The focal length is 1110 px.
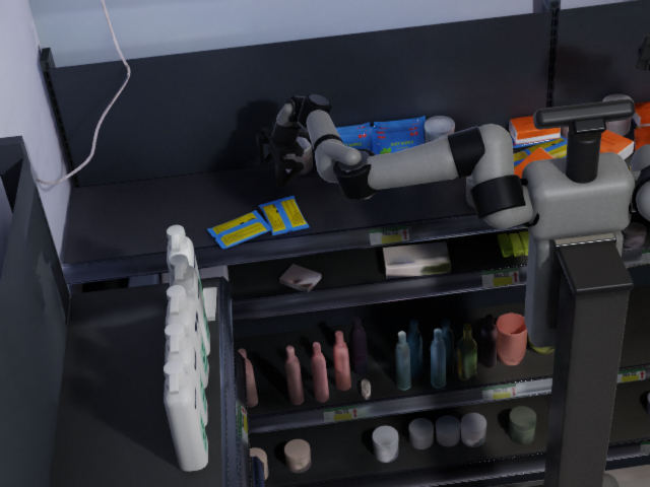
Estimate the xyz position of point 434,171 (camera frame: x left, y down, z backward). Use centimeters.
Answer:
(-20.7, -13.6, -210.0)

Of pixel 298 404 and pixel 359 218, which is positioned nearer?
pixel 359 218

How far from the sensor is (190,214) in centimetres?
264.5

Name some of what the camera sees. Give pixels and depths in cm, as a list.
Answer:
- pink cup (505, 327): 297.8 cm
- white pump bottle (186, 446): 194.9 cm
- dark purple bottle (359, 334): 290.4 cm
- white tub (382, 436): 305.1 cm
- white carton (437, 254): 268.3 cm
- wipes packet (236, 235): 254.7 cm

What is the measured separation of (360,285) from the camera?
2.66 meters

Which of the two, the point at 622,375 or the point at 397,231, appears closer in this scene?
the point at 397,231

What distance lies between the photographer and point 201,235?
257.9 centimetres

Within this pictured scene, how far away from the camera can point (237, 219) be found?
8.510ft

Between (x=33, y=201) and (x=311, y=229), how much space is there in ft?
2.23

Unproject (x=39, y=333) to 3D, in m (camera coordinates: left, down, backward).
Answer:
(0.534, 0.168, -2.068)

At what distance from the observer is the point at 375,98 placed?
2700mm

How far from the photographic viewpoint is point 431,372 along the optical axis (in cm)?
291.8

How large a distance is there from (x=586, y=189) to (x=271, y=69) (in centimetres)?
89.3

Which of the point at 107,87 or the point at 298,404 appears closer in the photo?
the point at 107,87

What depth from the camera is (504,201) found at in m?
2.05

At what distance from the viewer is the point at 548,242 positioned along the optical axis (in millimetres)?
2118

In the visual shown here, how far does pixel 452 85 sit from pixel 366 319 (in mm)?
786

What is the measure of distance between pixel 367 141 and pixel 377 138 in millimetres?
28
